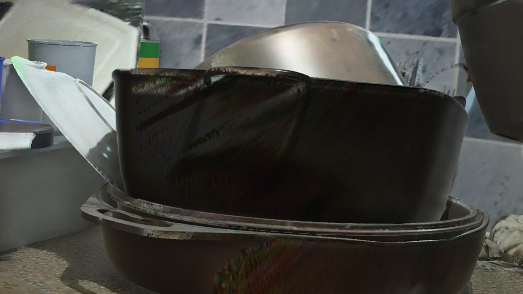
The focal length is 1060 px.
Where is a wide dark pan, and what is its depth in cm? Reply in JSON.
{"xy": [319, 270], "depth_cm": 80.0}
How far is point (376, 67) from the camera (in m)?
0.923
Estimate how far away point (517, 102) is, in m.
0.477
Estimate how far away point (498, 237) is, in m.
1.092
